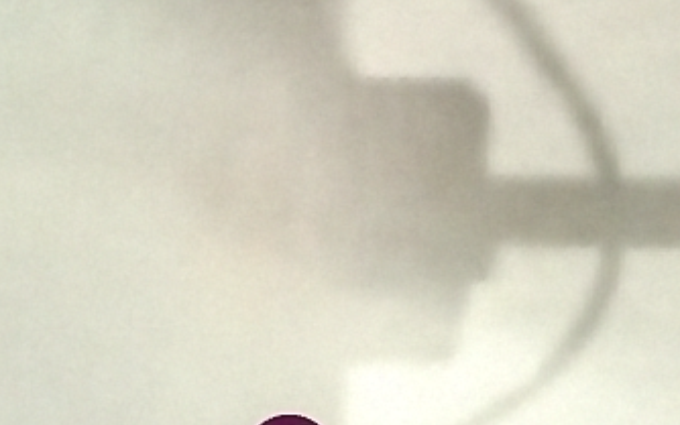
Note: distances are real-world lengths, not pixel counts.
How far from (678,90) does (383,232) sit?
54mm

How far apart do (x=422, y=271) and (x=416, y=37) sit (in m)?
0.048

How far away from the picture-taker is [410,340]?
0.813ft

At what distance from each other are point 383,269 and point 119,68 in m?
0.059

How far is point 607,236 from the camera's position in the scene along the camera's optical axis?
0.232 metres

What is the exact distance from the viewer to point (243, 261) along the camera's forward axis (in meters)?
0.235

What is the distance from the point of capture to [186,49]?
0.207m

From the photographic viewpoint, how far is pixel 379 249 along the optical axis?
0.234 metres

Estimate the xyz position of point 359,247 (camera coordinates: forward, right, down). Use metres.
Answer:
(0.233, 0.003, 0.006)

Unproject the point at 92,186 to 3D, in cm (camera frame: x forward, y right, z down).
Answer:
(22.5, -4.1, -0.4)

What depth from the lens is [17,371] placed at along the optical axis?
25.3cm

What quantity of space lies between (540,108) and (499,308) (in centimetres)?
4.3

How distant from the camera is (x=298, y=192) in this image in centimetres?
22.6

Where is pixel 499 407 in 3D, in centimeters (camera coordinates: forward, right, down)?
(25.9, 3.0, 3.7)

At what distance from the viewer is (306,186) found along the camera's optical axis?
225 mm

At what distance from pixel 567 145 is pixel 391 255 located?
36 millimetres

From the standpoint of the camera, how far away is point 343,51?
20.8 cm
